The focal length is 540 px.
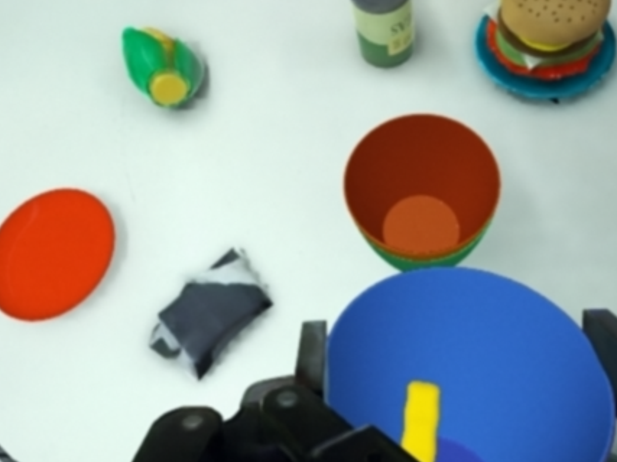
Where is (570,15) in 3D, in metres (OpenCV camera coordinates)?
(0.164, -0.135, 0.313)

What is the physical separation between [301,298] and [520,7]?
236 mm

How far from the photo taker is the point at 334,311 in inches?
13.69

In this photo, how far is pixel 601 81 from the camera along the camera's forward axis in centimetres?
36.4

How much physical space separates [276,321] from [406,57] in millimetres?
217

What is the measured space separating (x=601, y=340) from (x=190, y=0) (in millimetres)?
436

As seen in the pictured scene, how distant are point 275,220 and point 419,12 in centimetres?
20.6

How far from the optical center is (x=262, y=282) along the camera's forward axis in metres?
0.364

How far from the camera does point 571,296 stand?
1.057 ft

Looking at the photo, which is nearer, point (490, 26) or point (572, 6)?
point (572, 6)

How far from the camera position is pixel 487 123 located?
37.0cm

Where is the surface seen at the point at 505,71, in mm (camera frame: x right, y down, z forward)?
(146, -119, 378)

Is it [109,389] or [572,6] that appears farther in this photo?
[109,389]

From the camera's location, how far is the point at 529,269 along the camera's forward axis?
332 millimetres

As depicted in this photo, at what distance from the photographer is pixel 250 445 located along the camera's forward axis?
0.111m

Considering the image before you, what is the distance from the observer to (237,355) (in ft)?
1.150
